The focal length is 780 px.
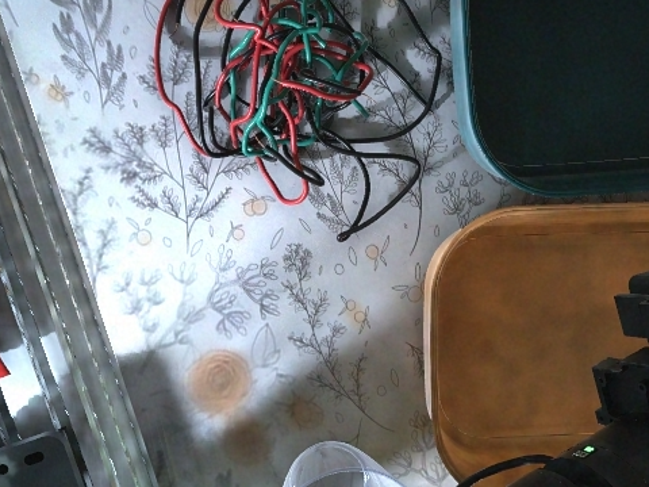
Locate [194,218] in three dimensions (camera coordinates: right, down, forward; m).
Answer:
(-0.077, -0.015, 0.460)

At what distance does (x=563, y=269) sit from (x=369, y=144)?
14.4 cm

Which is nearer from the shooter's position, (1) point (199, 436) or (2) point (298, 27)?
(2) point (298, 27)

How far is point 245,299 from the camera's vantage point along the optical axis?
46.6 cm

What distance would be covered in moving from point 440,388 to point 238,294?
136 mm

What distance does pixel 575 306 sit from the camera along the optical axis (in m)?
0.484

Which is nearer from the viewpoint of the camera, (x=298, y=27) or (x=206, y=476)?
(x=298, y=27)

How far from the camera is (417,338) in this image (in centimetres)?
47.8

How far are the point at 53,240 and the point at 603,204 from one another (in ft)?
1.049

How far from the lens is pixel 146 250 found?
1.504 ft

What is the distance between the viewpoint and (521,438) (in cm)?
48.3

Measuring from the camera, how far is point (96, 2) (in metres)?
0.448

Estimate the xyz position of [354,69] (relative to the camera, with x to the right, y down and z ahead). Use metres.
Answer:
(0.018, -0.104, 0.465)

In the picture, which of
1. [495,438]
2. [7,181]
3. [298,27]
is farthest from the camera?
[495,438]

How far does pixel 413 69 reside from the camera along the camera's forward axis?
18.46 inches

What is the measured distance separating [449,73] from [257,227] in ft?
0.490

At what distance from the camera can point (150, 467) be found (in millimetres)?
485
